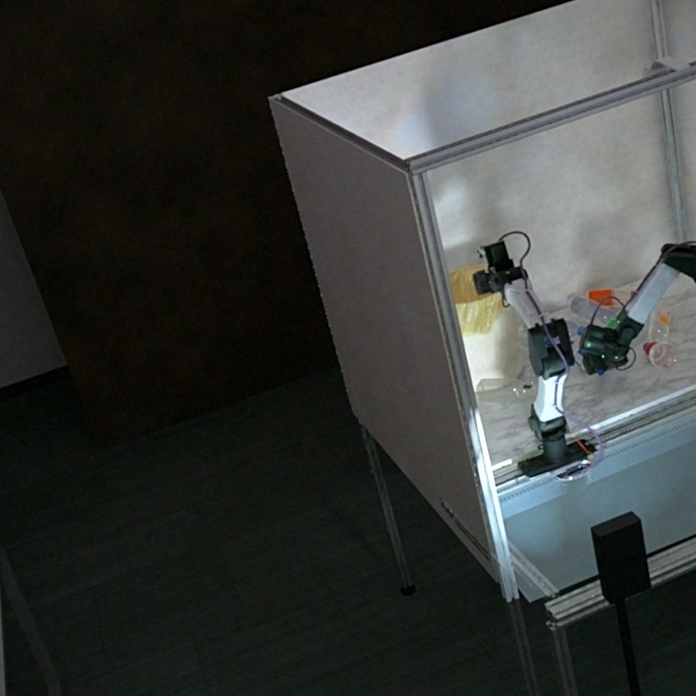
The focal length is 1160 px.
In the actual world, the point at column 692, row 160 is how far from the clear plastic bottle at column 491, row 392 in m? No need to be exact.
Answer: 1.0 m
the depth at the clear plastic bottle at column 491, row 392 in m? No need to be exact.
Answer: 3.3 m
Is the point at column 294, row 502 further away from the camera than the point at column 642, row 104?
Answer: yes
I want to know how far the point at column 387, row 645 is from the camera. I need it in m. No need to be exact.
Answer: 3.7 m
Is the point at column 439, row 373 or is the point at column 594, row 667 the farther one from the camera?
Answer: the point at column 594, row 667
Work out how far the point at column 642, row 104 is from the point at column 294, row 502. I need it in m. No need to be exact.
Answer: 2.0 m
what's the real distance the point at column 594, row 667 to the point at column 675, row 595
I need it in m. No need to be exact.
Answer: 0.4 m
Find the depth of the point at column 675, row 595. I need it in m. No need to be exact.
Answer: 3.6 m
